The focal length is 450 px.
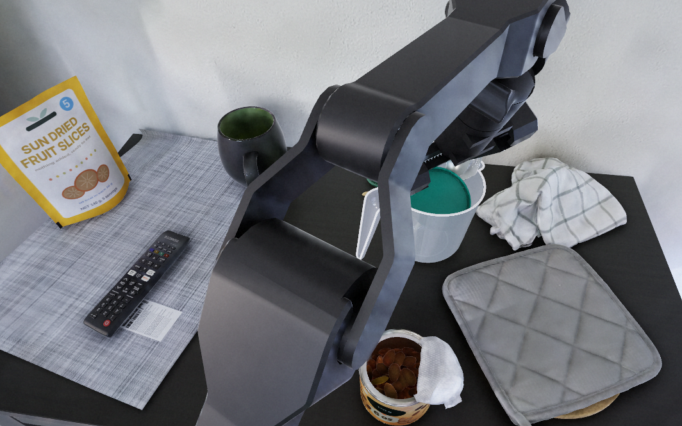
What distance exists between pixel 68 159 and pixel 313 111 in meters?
0.577

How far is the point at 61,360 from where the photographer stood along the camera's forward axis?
55.9cm

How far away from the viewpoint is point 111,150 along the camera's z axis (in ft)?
2.360

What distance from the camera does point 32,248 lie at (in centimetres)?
68.5

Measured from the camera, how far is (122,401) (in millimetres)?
522

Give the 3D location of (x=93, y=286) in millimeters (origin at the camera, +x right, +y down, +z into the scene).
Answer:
(-335, 101, 632)

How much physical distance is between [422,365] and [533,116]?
292 mm

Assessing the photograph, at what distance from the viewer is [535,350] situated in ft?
1.688

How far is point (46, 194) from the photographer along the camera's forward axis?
0.655 metres

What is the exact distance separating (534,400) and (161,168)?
0.674 meters

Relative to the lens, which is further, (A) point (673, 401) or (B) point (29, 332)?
(B) point (29, 332)

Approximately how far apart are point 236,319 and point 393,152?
10.2 centimetres

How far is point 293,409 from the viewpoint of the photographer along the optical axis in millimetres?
195

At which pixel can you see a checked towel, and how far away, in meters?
[556,202], 0.644 meters

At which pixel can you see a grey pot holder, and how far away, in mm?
(502, 311), 553 mm

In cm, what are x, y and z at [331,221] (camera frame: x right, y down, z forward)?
(-1.4, 1.3, 69.8)

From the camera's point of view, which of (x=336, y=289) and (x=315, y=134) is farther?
(x=315, y=134)

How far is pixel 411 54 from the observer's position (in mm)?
242

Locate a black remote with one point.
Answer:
(161,259)

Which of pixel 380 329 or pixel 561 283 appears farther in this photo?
pixel 561 283
